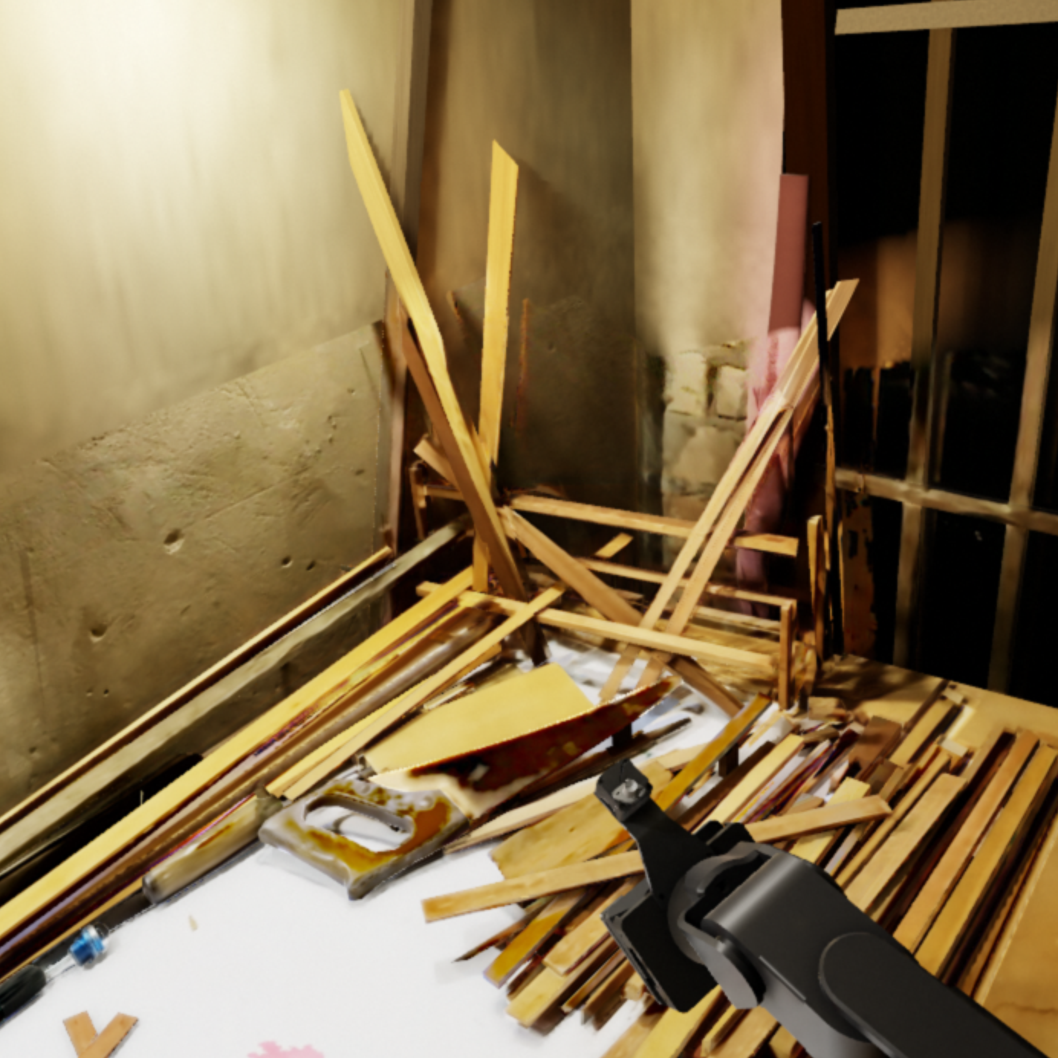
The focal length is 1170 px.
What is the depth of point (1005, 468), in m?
1.615
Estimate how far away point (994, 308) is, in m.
1.555
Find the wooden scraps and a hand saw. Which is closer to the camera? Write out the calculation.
Wooden scraps: at (713, 635), depth ≈ 135.6 cm
Hand saw: at (479, 782), depth ≈ 111.5 cm
Comparison: 111.5 < 135.6
Closer: hand saw
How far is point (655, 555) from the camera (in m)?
1.959
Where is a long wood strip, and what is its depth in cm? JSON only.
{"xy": [470, 902], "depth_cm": 94.9}
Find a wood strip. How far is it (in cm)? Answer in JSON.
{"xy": [867, 876], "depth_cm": 95.8}
